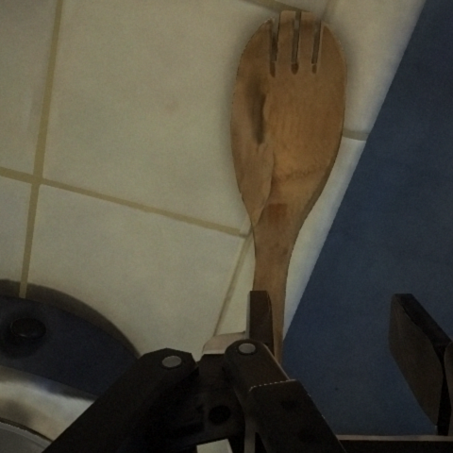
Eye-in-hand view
| the wooden cooking fork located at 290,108 position wrt fingertips | 0 inches to the left, 3 inches up, 3 inches forward. |
| point 259,32 position wrt fingertips | 1 inch to the left, 4 inches up, 3 inches forward. |
| point 25,154 position wrt fingertips | 5 inches to the left, 2 inches up, 3 inches forward. |
| point 165,341 position wrt fingertips | 3 inches to the left, 3 inches down, 4 inches forward. |
